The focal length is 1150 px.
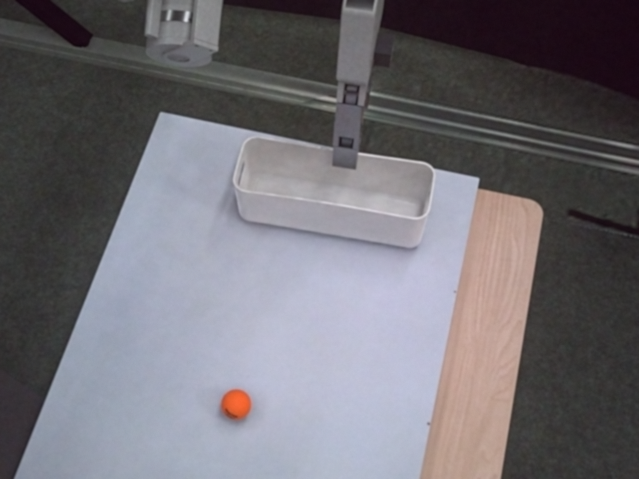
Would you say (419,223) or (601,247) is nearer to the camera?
(419,223)

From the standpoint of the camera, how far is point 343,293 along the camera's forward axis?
1.623m

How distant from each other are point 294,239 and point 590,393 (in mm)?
913

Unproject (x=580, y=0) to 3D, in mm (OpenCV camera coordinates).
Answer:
(573, -524, 2513)

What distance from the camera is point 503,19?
2.588 meters

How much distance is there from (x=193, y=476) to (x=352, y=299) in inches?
13.25

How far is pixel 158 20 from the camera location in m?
1.422

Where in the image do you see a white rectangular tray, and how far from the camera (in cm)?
(362, 206), 169.4 cm

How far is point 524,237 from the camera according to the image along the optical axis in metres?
1.705

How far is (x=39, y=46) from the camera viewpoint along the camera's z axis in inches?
107.02

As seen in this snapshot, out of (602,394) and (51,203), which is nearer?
(602,394)

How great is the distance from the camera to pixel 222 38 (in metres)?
2.777

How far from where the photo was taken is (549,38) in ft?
8.562

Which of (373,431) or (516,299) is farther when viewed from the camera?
(516,299)

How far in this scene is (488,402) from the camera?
1.560m

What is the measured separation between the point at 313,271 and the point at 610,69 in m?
1.278

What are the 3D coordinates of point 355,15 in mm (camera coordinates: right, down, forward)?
(43, -265, 1357)

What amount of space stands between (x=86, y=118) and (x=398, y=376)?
1.340m
